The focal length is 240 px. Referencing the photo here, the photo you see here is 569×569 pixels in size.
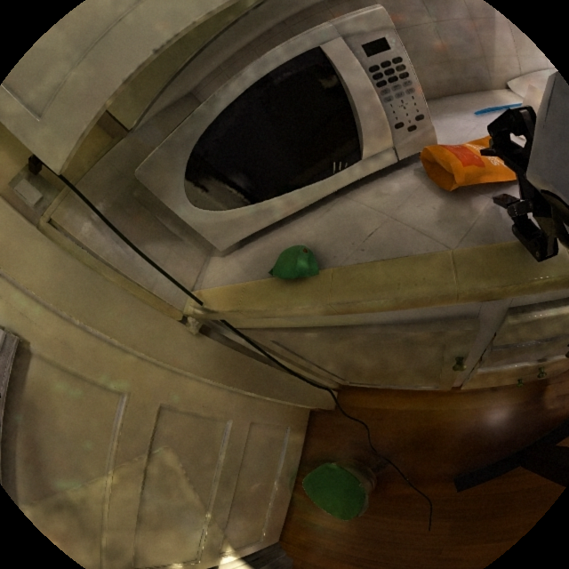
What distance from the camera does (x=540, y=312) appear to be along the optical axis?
0.19 metres

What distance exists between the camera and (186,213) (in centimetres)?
39.3

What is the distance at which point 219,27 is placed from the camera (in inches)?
7.13

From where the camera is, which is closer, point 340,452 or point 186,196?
point 186,196

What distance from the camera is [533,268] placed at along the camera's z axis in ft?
0.50

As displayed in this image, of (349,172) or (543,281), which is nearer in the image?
(543,281)

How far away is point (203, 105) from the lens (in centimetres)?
25.1

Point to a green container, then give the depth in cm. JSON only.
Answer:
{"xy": [324, 484], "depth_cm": 64.0}

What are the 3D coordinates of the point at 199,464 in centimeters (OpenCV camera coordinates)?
(-26.3, 55.8, 56.3)

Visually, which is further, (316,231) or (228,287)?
(228,287)

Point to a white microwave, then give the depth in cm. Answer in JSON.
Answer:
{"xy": [346, 125], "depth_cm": 28.3}

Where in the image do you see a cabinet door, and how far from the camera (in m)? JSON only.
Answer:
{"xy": [384, 352], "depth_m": 0.454}

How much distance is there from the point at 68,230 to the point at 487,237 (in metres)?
0.62

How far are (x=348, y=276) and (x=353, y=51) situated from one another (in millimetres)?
303

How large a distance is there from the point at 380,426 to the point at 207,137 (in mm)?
1164

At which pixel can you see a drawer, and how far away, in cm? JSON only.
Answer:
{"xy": [524, 330], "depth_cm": 22.8}

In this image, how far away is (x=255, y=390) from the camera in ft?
2.09

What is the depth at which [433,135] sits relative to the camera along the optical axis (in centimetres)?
27.4

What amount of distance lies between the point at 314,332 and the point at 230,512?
2.713ft

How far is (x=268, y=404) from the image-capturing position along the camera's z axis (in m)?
0.86

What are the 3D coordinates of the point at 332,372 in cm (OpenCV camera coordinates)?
(16.5, 30.4, 78.4)
